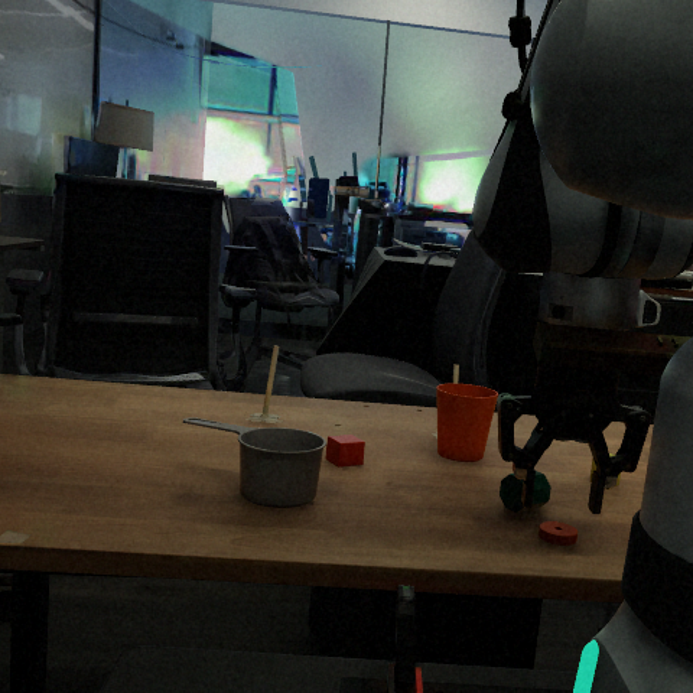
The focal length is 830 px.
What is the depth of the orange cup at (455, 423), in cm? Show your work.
Physical span ≈ 6.5 cm
Edge pixels: (437, 423), (490, 423)
Apparent span = 490 − 437 = 53 px
Distance from the camera = focal length × physical span / apparent span = 830 × 6.5 / 53 = 101.8 cm
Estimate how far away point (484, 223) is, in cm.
62.7
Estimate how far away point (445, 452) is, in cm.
101.6
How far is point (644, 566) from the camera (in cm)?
36.1
